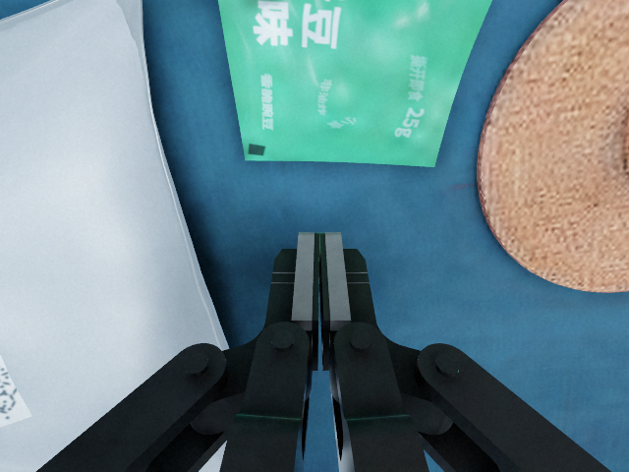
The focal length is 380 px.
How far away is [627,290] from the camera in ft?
0.655

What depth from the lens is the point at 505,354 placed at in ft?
0.729

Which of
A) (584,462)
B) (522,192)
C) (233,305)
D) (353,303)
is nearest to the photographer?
(584,462)

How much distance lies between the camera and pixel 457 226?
0.195 m

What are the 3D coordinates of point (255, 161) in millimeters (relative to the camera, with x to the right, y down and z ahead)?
(-29, -36, 184)

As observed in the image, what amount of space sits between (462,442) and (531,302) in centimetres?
14.9

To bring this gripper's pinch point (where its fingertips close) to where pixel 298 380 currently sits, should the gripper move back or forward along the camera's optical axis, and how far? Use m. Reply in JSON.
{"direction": "back", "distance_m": 0.043}

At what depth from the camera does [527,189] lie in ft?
0.592

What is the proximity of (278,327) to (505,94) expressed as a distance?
0.479 ft

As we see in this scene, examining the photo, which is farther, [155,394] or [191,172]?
[191,172]

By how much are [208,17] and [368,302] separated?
0.140 metres

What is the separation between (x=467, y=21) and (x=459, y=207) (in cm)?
9.0

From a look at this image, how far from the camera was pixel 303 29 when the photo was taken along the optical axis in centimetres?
12.7

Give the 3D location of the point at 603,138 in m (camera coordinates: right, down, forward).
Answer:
(0.131, -0.044, 0.172)

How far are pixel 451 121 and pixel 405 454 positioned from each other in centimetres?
15.3

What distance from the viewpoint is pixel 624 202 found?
0.599 ft

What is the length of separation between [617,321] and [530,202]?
0.098 metres

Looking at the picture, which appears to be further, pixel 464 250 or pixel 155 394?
pixel 464 250

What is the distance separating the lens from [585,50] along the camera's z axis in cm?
16.0

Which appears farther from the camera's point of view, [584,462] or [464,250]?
[464,250]

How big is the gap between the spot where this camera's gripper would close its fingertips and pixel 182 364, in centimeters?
5.3

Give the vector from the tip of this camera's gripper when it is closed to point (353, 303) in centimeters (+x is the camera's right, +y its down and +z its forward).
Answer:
(0.9, 0.8, -2.1)

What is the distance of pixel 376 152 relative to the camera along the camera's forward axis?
0.172 m

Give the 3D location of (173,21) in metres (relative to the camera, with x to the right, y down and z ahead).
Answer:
(-0.061, -0.092, 0.163)

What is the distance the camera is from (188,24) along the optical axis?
0.537ft

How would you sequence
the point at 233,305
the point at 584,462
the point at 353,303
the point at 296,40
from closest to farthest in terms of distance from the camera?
1. the point at 584,462
2. the point at 353,303
3. the point at 296,40
4. the point at 233,305

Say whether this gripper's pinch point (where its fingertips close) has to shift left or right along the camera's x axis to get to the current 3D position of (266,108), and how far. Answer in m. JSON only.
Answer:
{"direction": "left", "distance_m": 0.021}
